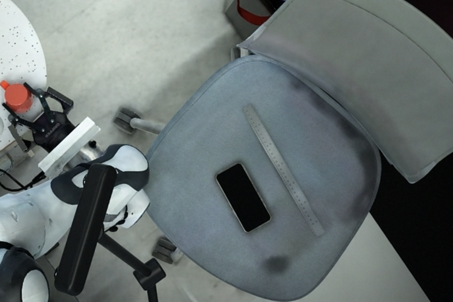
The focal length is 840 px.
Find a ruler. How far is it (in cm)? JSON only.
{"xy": [311, 214], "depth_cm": 188.6}
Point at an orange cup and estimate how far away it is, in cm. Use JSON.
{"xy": [22, 101], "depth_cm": 165.4}
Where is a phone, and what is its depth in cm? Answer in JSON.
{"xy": [233, 189], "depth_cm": 185.6}
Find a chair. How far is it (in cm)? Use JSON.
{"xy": [379, 62], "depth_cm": 164.1}
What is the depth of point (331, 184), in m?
1.904
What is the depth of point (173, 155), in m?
1.854
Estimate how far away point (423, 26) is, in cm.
152.1
